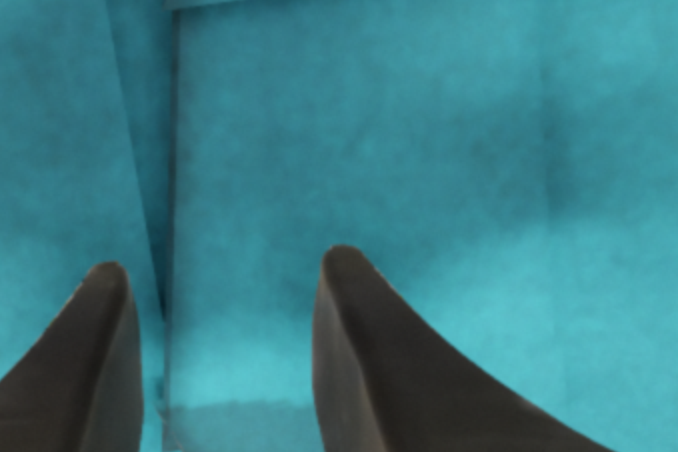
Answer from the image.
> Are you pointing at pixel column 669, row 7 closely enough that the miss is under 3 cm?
no
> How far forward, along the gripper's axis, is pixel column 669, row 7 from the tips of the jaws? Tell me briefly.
Looks like 2.0 cm.
